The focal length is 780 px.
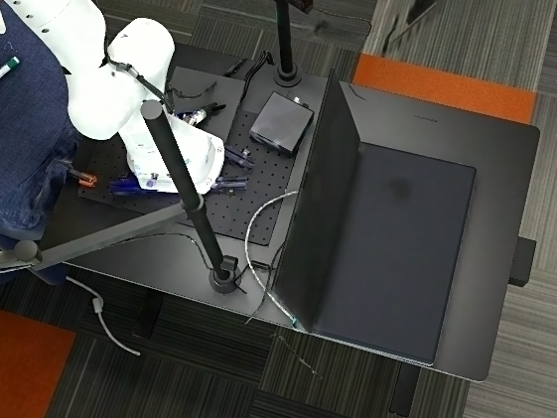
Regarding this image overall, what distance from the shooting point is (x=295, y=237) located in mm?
1411

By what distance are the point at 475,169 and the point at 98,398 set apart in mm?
1375

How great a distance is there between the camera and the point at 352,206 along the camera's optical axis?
1699mm

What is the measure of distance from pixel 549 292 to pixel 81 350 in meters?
1.477

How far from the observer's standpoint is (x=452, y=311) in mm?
1645

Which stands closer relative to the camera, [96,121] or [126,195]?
[96,121]

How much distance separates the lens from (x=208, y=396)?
2.378 meters

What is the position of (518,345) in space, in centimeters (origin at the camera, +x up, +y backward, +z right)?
(-41.5, -238.0, 73.2)

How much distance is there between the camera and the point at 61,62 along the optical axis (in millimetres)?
1379

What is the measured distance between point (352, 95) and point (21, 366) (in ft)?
4.559

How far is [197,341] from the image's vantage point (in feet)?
8.007

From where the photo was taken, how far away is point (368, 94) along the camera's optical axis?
183.6cm

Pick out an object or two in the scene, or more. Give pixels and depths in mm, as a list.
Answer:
- mini desktop computer (289, 129): 1760 mm
- open laptop computer (358, 291): 1633 mm

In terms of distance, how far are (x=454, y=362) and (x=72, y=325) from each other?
134.6 centimetres

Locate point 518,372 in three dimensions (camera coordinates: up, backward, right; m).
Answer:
(-0.494, -2.351, 0.724)

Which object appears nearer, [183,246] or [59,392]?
[183,246]

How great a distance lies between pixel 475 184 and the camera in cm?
174.3

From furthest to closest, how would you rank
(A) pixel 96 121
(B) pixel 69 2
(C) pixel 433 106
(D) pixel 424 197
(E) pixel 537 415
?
(E) pixel 537 415, (C) pixel 433 106, (D) pixel 424 197, (A) pixel 96 121, (B) pixel 69 2
